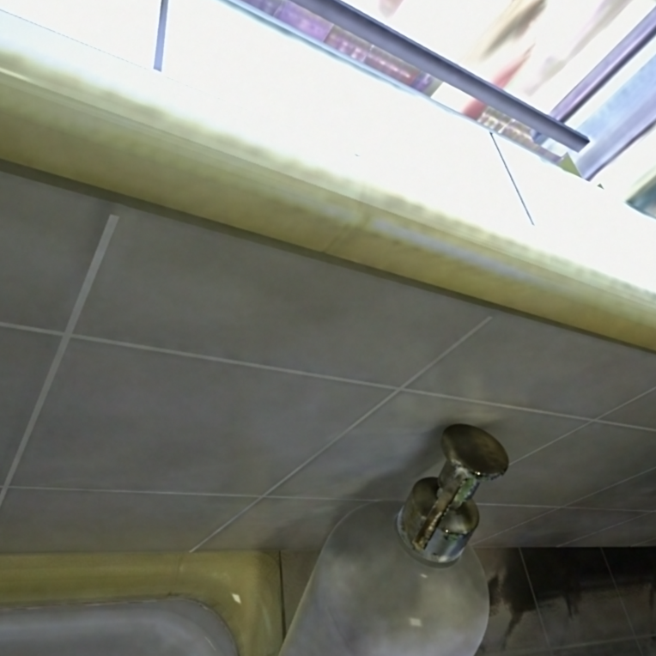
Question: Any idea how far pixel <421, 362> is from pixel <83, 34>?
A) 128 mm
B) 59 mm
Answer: A

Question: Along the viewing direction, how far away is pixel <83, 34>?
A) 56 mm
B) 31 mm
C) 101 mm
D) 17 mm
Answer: C

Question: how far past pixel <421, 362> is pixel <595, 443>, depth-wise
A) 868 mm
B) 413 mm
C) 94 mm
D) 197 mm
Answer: C

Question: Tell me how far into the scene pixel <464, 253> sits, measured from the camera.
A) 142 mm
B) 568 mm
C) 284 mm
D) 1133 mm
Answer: A

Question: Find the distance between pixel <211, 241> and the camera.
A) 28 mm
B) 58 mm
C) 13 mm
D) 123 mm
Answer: D

